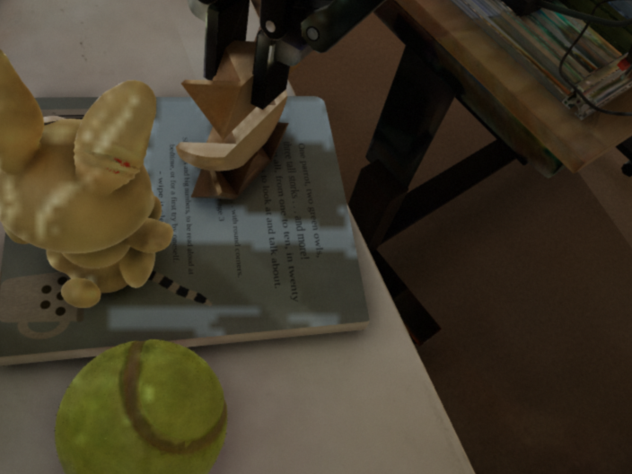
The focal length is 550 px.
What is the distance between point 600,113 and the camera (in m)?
0.757

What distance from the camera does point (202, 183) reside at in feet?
0.979

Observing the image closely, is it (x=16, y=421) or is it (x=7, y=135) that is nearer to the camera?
(x=7, y=135)

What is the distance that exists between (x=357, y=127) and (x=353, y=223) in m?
1.505

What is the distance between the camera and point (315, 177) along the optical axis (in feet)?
1.073

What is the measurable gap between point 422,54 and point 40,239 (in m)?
0.760

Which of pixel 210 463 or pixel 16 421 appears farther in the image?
pixel 16 421

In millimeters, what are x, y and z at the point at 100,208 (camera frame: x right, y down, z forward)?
(-79, -10, 204)

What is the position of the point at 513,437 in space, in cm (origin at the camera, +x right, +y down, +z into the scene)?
(49.8, 50.5, 136.5)

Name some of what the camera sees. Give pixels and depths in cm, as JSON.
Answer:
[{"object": "cream bunny toy", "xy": [51, 194], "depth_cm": 19.8}, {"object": "green ball", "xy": [174, 415], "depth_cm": 19.1}]

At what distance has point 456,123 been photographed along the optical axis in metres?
1.861

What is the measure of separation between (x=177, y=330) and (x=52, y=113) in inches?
6.15

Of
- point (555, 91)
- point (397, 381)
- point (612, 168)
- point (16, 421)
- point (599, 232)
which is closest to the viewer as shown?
point (16, 421)

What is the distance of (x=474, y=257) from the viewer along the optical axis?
1.609 meters

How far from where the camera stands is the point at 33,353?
256 millimetres

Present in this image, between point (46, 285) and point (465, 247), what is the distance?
1469mm

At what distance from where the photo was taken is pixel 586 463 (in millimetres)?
1356

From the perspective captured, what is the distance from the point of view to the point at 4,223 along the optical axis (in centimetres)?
21.0
